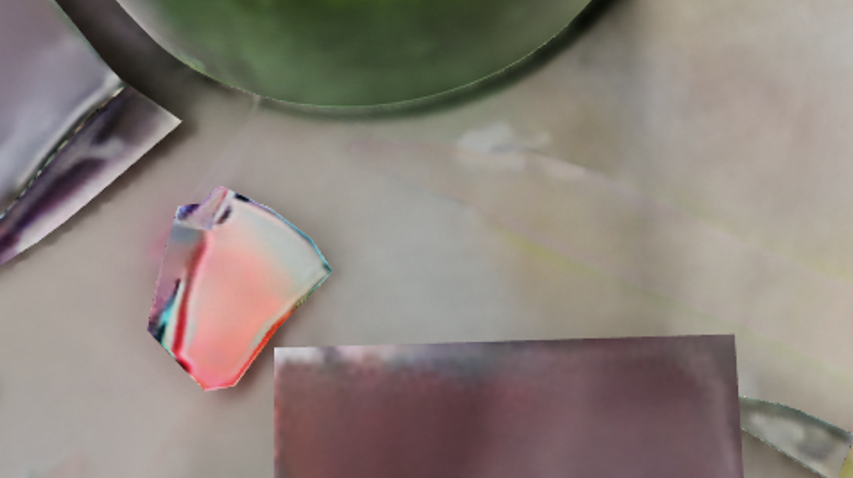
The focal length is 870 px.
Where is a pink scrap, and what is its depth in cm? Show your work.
Position in the image: (217, 244)
Edge pixels: (162, 347), (277, 213)
Apparent span = √((277 - 162)² + (347 - 213)²) = 177 px
True span ≈ 3.1 cm
Distance = focal length · true span / apparent span = 870 · 3.1 / 177 = 15.2 cm
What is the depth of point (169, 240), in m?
0.154
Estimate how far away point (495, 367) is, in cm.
8.6
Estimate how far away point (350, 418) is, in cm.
8.2
